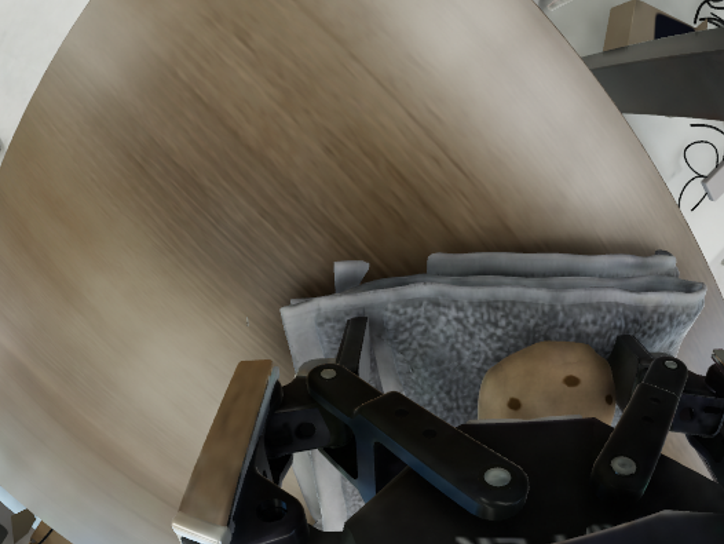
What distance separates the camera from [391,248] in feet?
0.514

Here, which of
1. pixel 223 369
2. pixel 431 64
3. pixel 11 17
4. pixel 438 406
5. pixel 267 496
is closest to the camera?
pixel 267 496

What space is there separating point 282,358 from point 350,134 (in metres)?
0.092

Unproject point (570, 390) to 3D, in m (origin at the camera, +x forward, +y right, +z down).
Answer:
(0.119, 0.064, 0.036)

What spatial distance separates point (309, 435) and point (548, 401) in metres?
0.071

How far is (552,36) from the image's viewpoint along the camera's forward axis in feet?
0.413

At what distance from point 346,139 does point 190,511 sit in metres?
0.120

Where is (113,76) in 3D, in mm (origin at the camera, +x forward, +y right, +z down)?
(138, -96, -75)

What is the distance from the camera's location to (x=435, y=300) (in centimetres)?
14.8

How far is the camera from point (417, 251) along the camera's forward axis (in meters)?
0.156

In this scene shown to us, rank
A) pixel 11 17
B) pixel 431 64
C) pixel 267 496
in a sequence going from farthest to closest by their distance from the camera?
pixel 11 17, pixel 431 64, pixel 267 496

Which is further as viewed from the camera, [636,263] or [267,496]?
[636,263]

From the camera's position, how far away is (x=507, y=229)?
0.152 metres

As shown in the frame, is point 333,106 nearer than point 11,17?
Yes

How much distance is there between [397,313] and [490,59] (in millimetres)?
94

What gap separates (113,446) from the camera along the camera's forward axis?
0.665 ft

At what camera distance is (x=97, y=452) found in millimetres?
206

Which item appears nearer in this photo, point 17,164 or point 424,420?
point 424,420

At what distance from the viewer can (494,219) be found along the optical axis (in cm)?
15.1

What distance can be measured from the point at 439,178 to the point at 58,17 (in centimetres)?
112.0

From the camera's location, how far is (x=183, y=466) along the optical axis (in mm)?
203

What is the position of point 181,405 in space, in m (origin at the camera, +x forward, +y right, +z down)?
(0.188, -0.087, 0.061)

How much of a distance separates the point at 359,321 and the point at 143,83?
0.120 m
